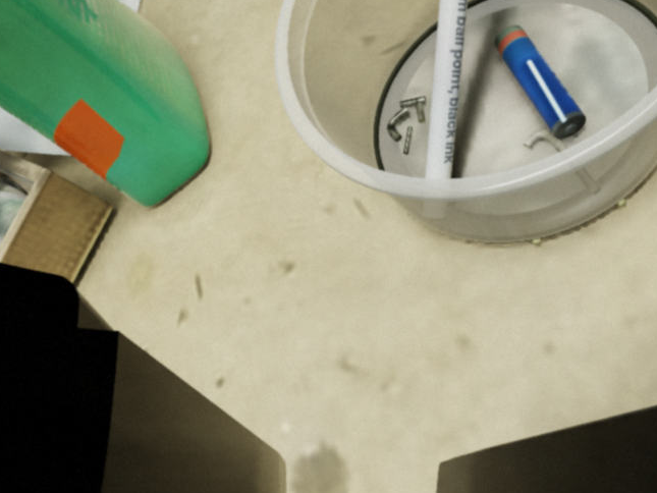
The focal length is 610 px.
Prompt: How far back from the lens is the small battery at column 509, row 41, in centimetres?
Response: 20.6 cm or so.

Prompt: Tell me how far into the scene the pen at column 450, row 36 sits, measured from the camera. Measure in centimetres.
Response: 18.5 cm or so.

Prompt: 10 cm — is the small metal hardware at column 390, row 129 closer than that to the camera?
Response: No.

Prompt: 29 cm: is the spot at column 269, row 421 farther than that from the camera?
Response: No.

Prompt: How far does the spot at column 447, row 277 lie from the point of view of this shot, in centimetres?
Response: The camera is 20.0 cm from the spot at column 447, row 277.

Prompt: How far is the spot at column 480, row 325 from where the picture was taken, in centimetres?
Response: I'd estimate 19.0 cm.

